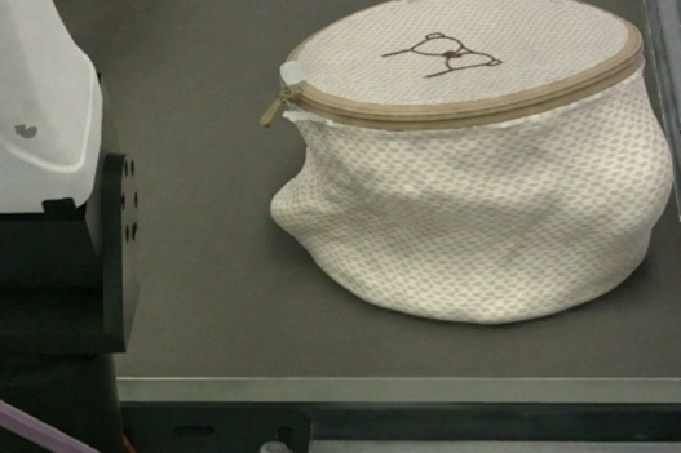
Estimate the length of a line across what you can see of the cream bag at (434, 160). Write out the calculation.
True span ≈ 16.4 cm
Opposite edges: (291, 179), (662, 132)
Span in pixels = √((662 − 291)² + (179 − 132)²) = 374 px
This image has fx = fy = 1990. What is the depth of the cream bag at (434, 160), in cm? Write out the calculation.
Depth = focal length × true span / span in pixels = 1990 × 16.4 / 374 = 87.3 cm
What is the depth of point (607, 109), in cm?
82.4
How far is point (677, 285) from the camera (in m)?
0.86
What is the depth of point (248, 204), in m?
0.95
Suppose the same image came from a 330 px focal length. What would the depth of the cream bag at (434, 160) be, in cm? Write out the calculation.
Depth = focal length × true span / span in pixels = 330 × 16.4 / 374 = 14.5 cm
